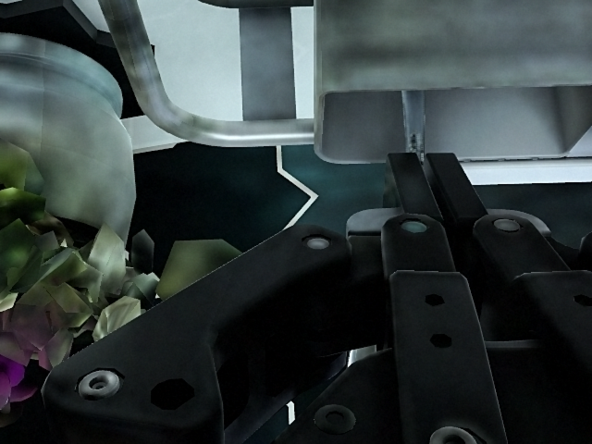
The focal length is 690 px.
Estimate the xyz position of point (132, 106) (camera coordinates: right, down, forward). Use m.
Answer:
(-0.098, -0.069, 0.412)

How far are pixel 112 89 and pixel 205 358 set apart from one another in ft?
0.992

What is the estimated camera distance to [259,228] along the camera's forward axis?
1.440 ft

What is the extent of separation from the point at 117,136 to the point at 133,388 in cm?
28.1

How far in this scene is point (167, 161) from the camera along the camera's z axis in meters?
0.472

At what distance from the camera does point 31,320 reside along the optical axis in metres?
0.269

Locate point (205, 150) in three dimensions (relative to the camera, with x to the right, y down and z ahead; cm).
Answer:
(-6.1, -4.9, 46.8)

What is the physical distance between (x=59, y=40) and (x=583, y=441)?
32.8 cm

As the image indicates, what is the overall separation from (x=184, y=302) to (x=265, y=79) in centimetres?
11.6

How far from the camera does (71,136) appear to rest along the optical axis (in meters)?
0.322

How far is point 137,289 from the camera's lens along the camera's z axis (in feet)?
1.034

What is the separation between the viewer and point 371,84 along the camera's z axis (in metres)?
0.155

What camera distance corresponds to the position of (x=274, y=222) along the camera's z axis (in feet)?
1.437

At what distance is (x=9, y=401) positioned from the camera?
305 mm

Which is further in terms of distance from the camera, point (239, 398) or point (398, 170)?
point (398, 170)

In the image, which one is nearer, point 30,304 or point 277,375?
point 277,375

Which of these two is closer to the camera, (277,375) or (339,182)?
(277,375)
